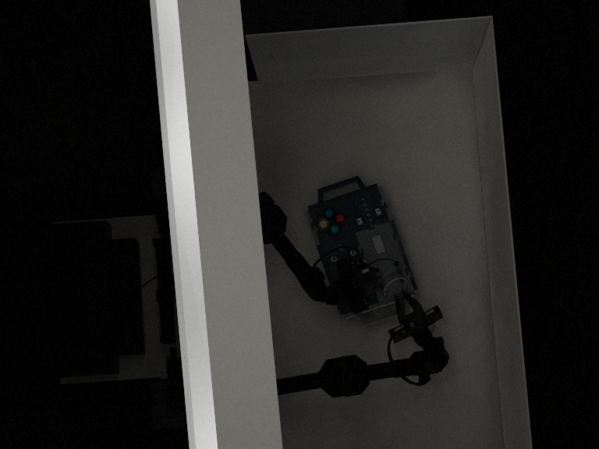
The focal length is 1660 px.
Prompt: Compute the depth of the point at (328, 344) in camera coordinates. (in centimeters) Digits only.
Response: 455

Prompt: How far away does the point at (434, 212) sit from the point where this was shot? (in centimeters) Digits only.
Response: 459

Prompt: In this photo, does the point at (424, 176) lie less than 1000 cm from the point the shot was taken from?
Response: Yes

